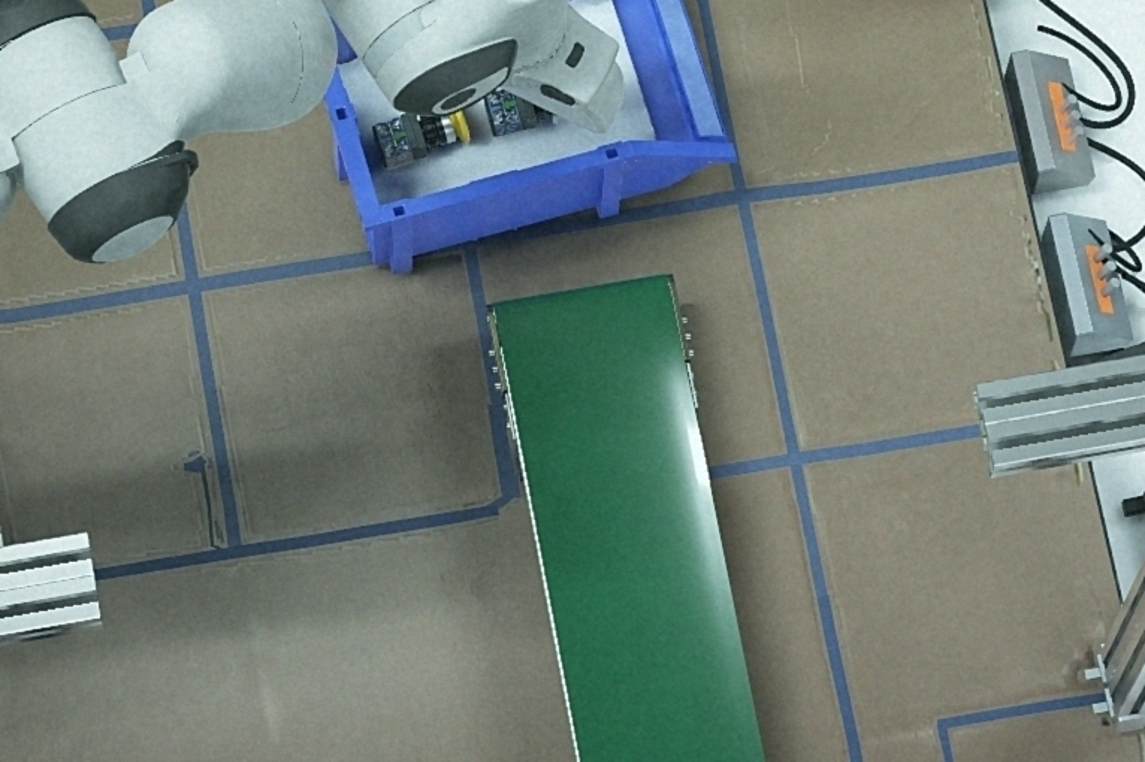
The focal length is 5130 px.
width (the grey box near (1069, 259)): 6 cm
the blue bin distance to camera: 442 cm
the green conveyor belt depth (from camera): 428 cm
